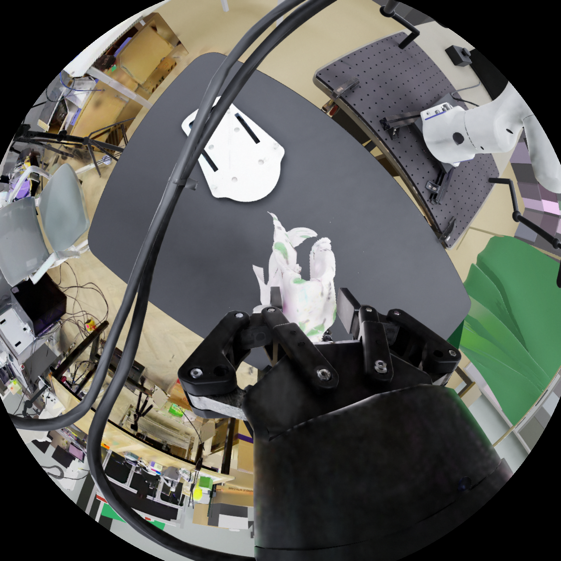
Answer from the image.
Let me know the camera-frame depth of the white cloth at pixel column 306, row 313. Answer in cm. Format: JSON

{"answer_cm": 15}

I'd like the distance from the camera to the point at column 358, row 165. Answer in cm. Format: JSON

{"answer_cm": 43}

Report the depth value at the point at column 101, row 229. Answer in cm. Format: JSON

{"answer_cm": 44}

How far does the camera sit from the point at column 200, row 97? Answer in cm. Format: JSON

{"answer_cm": 35}

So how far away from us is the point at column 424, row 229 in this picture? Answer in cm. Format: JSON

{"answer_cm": 50}

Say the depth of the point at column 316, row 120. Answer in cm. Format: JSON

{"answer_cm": 39}

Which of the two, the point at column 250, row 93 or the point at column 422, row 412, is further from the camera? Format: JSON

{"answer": "point at column 250, row 93"}

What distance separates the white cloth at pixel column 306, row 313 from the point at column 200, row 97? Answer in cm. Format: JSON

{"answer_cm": 56}

